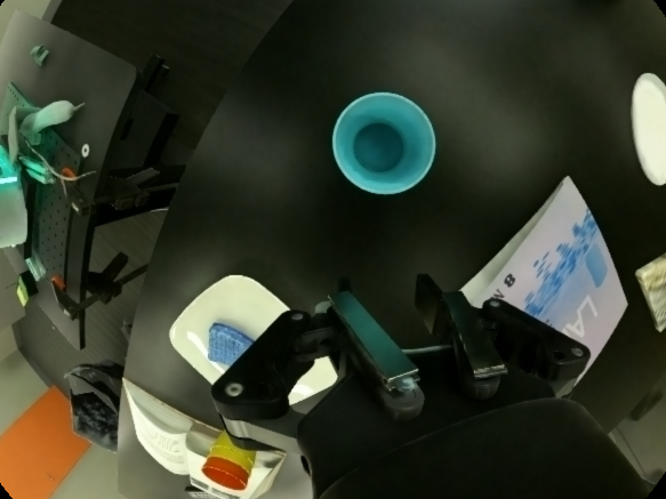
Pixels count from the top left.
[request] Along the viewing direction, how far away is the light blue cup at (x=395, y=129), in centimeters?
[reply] Looks like 26 cm.
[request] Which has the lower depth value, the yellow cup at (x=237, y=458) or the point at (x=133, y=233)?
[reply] I'd say the yellow cup at (x=237, y=458).
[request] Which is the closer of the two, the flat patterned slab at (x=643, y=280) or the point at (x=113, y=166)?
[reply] Pretty sure it's the flat patterned slab at (x=643, y=280).
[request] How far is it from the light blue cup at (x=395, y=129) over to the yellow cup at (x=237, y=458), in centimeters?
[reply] About 49 cm apart.
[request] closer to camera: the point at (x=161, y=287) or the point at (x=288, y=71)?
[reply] the point at (x=288, y=71)
